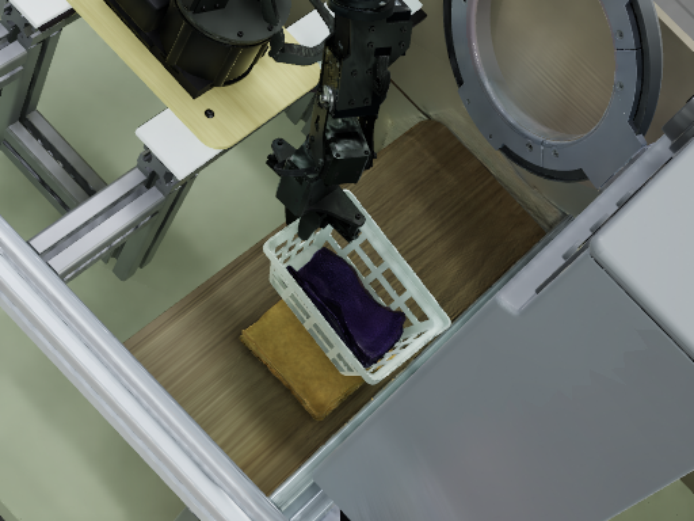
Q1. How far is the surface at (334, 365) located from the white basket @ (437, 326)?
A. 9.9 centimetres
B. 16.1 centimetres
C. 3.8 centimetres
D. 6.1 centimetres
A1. A. 9.9 centimetres

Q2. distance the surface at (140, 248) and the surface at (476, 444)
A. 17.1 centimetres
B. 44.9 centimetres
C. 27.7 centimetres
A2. B. 44.9 centimetres

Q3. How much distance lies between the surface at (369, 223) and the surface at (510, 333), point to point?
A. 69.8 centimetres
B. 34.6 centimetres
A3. B. 34.6 centimetres

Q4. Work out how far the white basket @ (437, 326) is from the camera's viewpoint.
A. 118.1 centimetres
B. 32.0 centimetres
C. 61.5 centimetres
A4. A. 118.1 centimetres

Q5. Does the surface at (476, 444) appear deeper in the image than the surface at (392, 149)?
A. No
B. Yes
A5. A. No

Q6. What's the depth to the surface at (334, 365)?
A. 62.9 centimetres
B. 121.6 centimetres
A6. B. 121.6 centimetres

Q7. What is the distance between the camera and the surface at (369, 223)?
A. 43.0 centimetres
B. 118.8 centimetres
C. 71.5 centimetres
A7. B. 118.8 centimetres

